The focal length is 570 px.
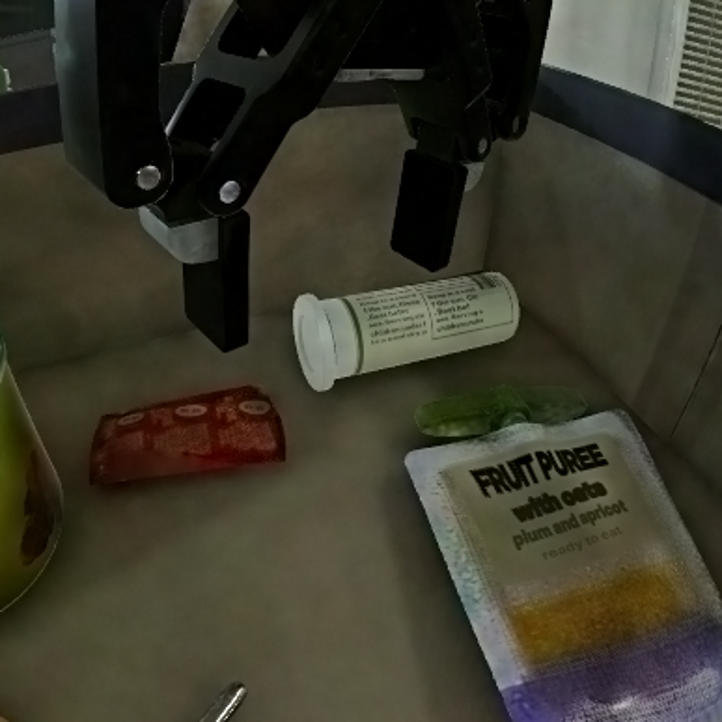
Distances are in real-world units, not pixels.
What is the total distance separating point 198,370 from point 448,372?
102 millimetres

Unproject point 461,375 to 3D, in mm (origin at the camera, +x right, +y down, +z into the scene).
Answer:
(41, 6, 227)

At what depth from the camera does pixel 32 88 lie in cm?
15.9

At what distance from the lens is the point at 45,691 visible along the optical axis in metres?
0.12

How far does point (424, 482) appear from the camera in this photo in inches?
6.55

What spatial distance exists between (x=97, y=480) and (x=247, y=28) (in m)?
0.14

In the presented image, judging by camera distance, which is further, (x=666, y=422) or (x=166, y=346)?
(x=166, y=346)

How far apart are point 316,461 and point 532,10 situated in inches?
6.33

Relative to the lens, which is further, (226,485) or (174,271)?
(174,271)

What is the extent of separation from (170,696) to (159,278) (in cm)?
16.2

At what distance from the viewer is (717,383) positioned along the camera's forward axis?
16.9cm

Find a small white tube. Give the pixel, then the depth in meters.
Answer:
(390,318), 0.206 meters

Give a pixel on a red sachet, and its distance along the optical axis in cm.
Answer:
(252, 426), 19.7 cm

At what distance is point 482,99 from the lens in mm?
147

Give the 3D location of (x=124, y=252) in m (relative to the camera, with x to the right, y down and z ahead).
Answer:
(-0.095, -0.043, 0.210)

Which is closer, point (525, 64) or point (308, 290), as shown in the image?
point (525, 64)

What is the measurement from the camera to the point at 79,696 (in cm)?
11.7

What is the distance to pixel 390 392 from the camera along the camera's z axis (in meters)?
0.22

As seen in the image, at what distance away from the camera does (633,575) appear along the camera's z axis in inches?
5.12
